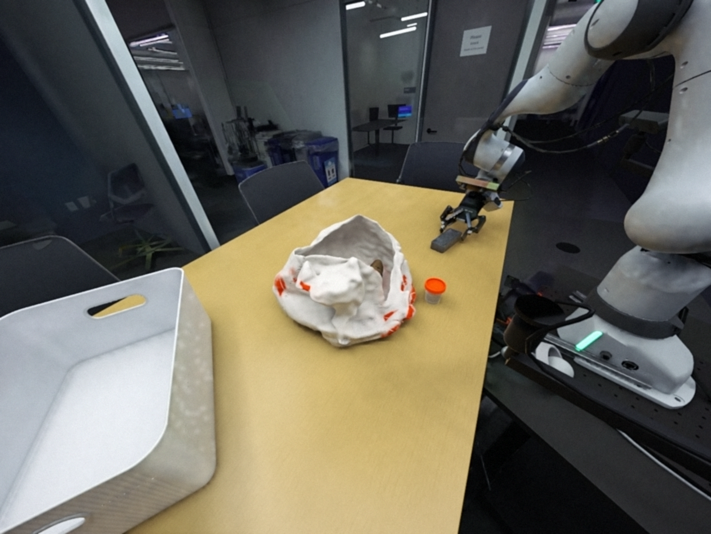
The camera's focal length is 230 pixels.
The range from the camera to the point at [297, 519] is 31.2 cm.
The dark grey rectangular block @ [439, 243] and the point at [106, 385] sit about 89.2 cm from each other.
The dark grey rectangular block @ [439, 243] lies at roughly 77.6 cm from the camera.
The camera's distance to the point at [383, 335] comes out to 49.9 cm.
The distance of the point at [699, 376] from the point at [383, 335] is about 66.3 cm.
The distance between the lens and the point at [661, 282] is 40.5 cm.
